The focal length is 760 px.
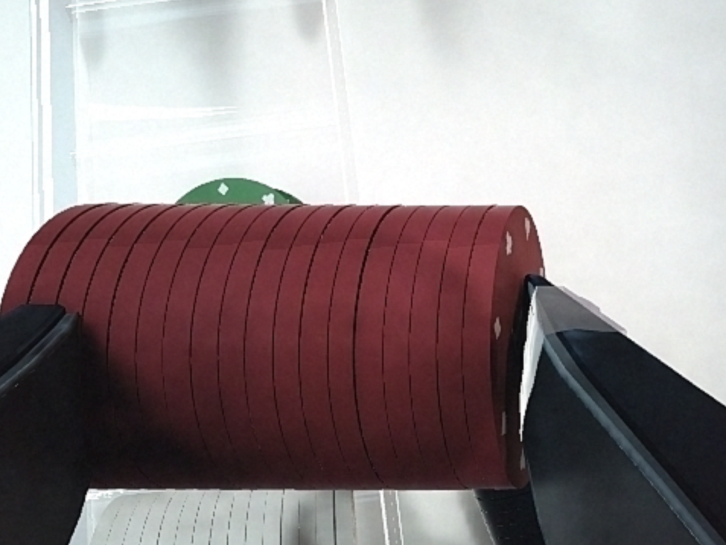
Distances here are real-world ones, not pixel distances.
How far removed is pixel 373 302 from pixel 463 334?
0.011 meters

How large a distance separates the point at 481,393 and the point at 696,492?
33mm

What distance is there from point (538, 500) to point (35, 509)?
55 mm

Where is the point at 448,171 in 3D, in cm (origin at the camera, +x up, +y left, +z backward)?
(3.3, -2.8, -24.9)

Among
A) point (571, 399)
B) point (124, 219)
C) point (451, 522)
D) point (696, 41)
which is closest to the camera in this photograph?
point (571, 399)

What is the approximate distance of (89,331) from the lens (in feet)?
0.289

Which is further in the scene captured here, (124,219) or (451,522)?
(451,522)

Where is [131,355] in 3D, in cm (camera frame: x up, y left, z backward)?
(-0.9, 2.6, -8.8)

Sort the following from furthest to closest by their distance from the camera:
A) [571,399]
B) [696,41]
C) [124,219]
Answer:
[696,41] > [124,219] > [571,399]

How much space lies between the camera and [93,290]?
89 mm

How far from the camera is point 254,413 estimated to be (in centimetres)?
8.9

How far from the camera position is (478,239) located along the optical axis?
0.094m

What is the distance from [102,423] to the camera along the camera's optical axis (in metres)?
0.089

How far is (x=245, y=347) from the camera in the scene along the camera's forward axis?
88mm

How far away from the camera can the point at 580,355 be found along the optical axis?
0.258 feet

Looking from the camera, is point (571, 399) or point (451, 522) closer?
point (571, 399)

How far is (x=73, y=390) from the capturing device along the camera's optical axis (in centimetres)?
8.7

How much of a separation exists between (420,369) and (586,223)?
0.559 ft

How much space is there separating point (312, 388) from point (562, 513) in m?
0.030

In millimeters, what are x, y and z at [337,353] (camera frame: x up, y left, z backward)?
(-9, 3, -88)

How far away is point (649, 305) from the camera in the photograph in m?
0.237
